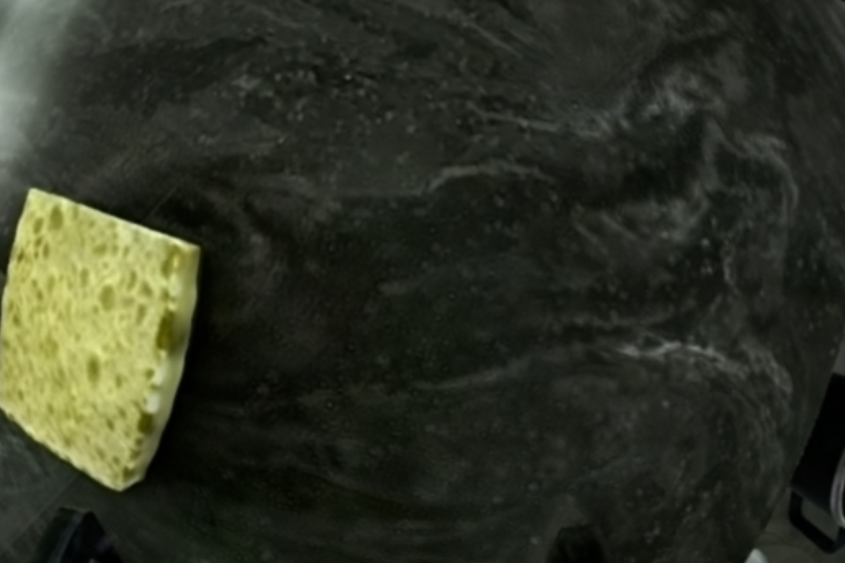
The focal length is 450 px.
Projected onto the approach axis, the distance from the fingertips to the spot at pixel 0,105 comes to 4.3 inches.
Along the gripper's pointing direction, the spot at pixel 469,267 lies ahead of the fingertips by 2.1 inches.
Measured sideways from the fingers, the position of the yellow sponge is 3.1 inches left.
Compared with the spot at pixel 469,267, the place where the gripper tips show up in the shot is lower.
